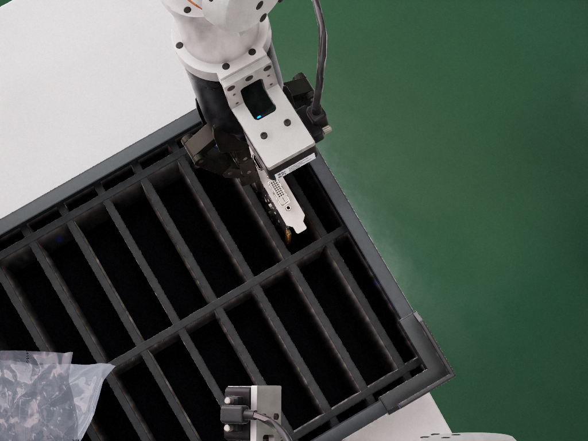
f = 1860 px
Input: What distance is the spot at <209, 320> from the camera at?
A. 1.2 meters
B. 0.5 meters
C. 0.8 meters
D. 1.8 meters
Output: D
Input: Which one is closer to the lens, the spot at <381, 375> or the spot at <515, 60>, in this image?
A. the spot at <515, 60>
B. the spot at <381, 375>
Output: B
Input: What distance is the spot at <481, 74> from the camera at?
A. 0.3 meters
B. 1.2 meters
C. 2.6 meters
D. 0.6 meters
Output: C
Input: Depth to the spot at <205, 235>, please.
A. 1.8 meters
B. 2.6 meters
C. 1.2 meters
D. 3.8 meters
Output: A
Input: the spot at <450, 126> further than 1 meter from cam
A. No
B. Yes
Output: B
